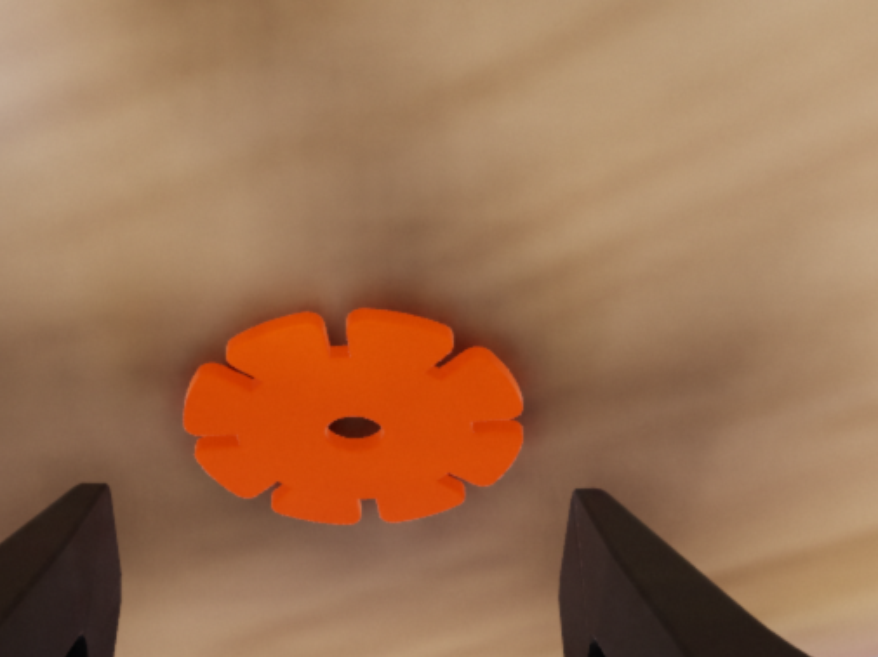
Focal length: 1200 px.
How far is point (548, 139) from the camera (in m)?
0.092
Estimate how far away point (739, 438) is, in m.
0.121
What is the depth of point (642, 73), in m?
0.087
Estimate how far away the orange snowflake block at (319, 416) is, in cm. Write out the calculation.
Actual size ≈ 3.3 cm
Edges: (182, 422), (523, 409)
Apparent size = √((523 − 182)² + (422 − 409)²) = 341 px
Distance from the camera = focal length × actual size / apparent size = 1200 × 3.3 / 341 = 11.6 cm
